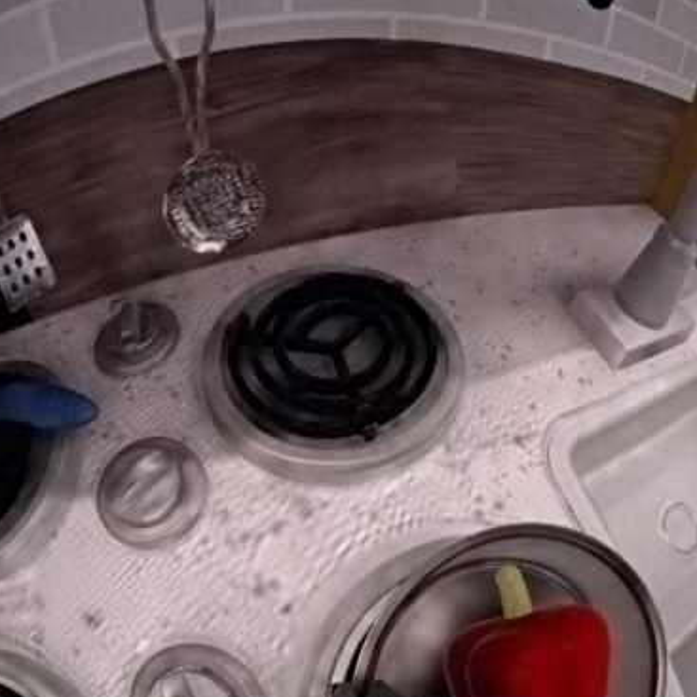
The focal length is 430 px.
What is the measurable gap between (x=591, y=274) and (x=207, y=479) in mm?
285

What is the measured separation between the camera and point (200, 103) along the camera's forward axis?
14.5 cm

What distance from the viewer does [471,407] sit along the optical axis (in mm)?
201

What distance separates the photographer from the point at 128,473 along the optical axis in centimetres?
15.1

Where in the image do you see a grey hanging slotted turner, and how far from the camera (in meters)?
[21,297], 0.170 meters

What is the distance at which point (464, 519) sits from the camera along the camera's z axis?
0.165 metres

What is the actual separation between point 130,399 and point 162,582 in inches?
3.77

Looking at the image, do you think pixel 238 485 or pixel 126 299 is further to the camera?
pixel 126 299

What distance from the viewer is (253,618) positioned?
136 millimetres

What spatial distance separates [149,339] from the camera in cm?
21.1

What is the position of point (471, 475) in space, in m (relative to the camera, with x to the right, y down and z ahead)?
(0.055, 0.055, 0.178)

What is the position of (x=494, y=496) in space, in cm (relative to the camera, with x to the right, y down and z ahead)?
(6.4, 6.3, 17.1)

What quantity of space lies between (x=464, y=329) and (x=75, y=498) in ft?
0.721

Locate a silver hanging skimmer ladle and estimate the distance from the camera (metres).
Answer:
(202,156), 0.162 metres

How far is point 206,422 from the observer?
192mm

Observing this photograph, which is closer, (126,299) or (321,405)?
(321,405)

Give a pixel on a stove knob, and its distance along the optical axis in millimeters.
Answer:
(150, 494), 155 millimeters

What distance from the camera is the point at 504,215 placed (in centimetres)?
32.1

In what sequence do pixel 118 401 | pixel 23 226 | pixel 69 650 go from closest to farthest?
pixel 69 650
pixel 23 226
pixel 118 401
